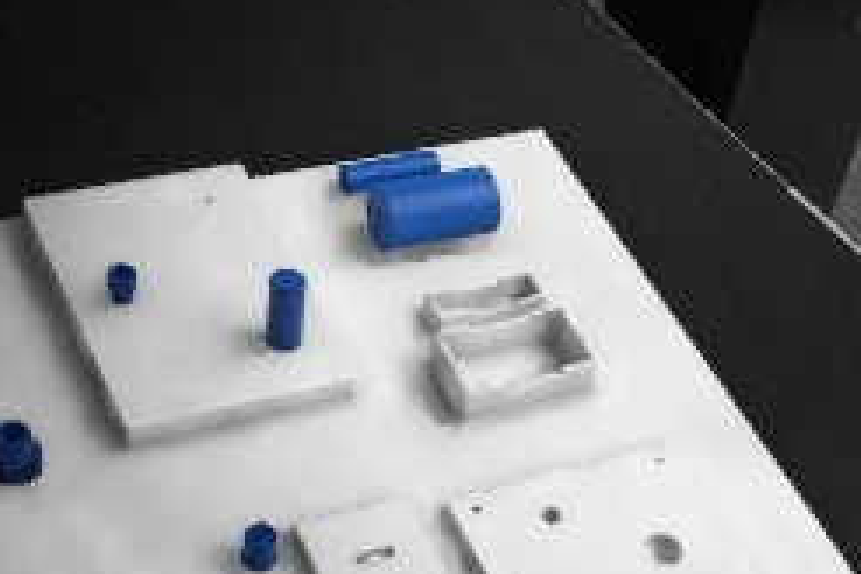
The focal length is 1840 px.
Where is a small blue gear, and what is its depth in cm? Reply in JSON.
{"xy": [15, 446], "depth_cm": 73.6}
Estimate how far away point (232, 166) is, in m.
0.88
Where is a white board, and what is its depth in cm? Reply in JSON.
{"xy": [491, 414], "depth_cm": 82.4}
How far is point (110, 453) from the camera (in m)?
0.77
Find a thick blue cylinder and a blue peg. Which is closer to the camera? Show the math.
Thick blue cylinder: at (418, 204), depth ≈ 86.3 cm
Blue peg: at (288, 292), depth ≈ 78.2 cm
Compare the depths: 78.2 < 86.3
Answer: blue peg
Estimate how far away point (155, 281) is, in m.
0.82
